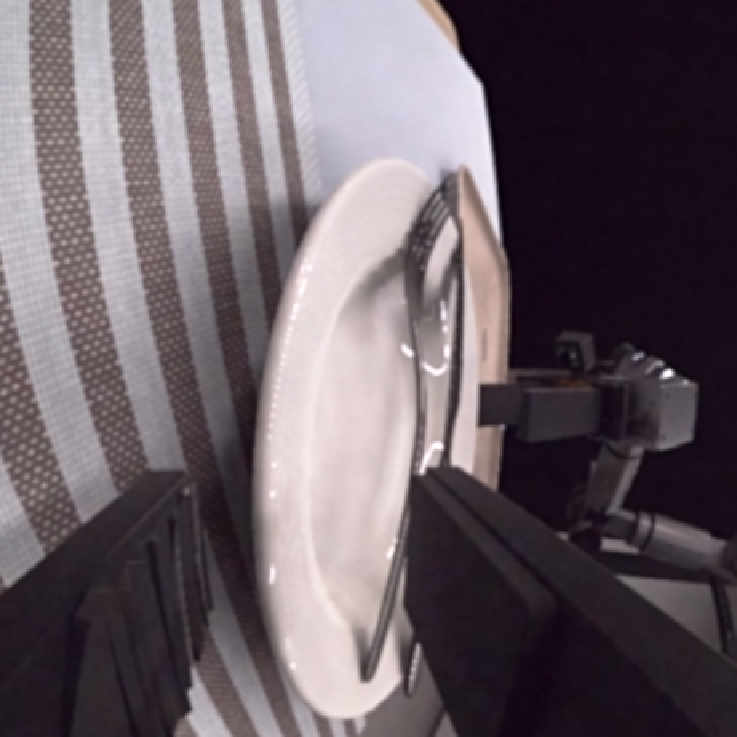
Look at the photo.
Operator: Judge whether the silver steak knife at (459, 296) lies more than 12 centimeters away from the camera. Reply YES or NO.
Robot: YES
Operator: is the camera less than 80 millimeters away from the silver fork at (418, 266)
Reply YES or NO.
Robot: NO
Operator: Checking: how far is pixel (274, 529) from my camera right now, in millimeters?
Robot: Approximately 81 millimeters.
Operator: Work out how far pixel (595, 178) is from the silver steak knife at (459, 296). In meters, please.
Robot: About 1.147 meters apart.
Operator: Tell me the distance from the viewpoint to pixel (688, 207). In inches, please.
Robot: I'd estimate 38.9 inches.
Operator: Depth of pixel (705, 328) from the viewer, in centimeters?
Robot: It's 112.4 centimeters away.
